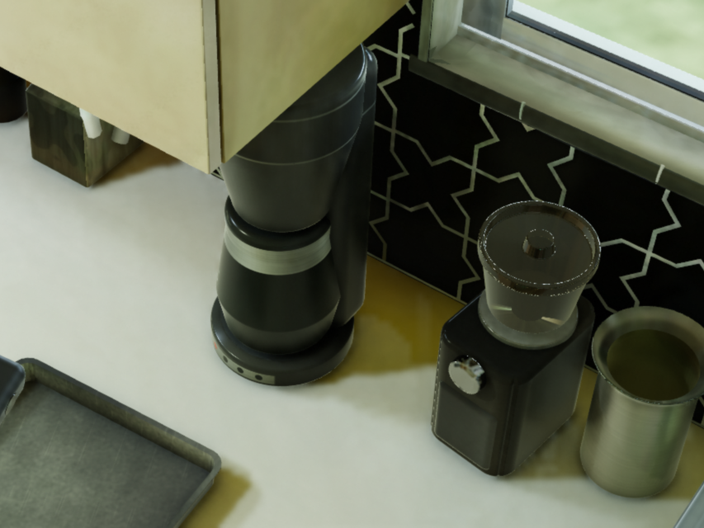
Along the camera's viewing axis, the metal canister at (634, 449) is 1.6 m out.
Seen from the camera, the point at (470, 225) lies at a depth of 1.8 m.
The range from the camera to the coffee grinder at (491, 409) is 1.6 m.
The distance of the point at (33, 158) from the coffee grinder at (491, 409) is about 0.7 m.
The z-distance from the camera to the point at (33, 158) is 2.0 m.
